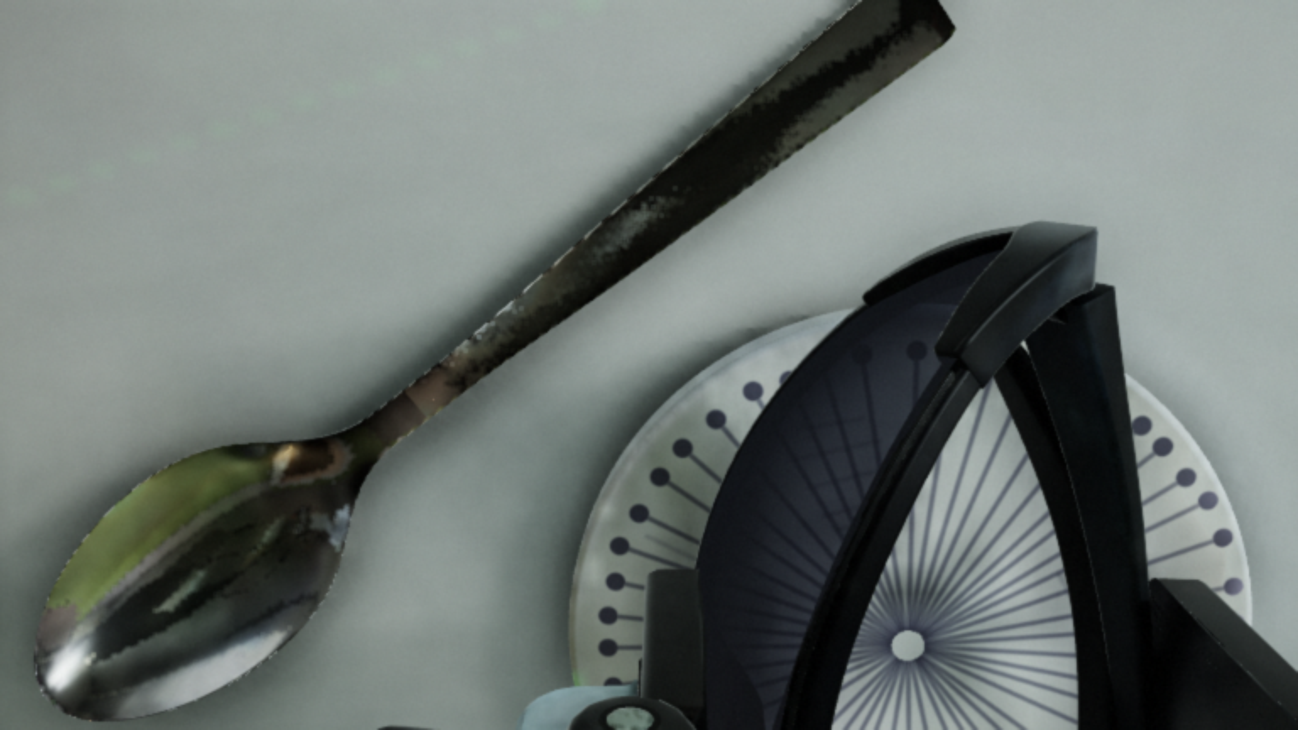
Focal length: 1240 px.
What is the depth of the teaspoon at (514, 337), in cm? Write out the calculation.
True size ≈ 16.5 cm
Endpoints: (42, 692), (948, 13)
Apparent size = √((948 − 42)² + (692 − 13)²) = 1132 px
Depth = focal length × true size / apparent size = 1240 × 16.5 / 1132 = 18.1 cm
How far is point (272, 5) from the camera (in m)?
0.178
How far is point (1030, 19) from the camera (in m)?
0.174
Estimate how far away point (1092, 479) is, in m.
0.147
